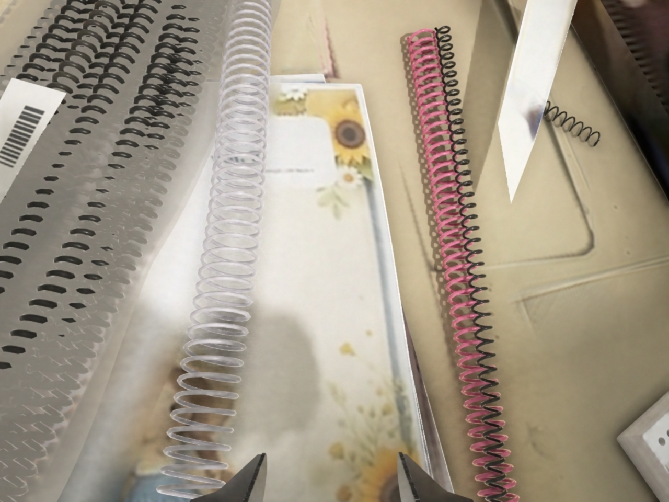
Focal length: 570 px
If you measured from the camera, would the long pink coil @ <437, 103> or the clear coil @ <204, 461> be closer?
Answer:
the clear coil
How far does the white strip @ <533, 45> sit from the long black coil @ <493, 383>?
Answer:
176 mm
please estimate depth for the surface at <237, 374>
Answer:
226 mm
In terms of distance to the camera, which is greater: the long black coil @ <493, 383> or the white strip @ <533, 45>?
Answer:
the white strip
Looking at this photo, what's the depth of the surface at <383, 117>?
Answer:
309 mm
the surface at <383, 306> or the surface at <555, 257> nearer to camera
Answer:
the surface at <383, 306>
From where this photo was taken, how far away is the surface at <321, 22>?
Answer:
325 mm
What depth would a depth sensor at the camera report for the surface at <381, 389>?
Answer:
235 mm
